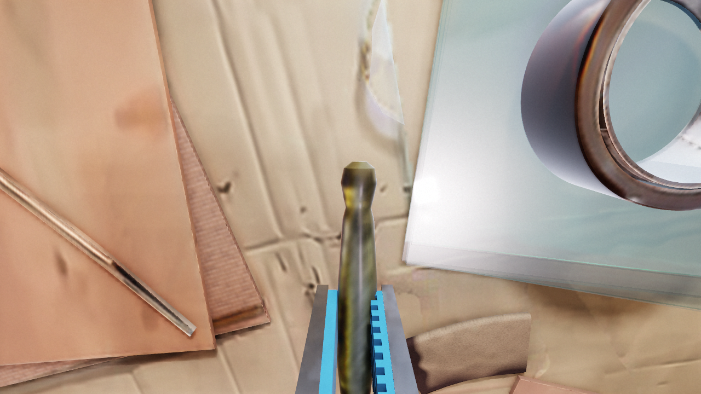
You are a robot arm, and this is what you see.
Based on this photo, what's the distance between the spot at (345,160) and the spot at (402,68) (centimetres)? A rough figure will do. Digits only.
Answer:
6
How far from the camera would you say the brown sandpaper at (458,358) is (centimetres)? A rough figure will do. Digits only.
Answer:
20
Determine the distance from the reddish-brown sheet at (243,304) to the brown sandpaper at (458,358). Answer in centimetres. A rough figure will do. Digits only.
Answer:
14
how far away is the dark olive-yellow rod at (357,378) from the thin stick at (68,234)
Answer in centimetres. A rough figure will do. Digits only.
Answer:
18
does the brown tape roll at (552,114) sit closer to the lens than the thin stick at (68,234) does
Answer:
Yes.
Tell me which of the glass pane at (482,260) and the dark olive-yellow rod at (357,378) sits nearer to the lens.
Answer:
dark olive-yellow rod
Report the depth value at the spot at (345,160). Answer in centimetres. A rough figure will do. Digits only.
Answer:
18
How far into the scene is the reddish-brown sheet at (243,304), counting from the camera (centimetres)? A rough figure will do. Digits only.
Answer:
20
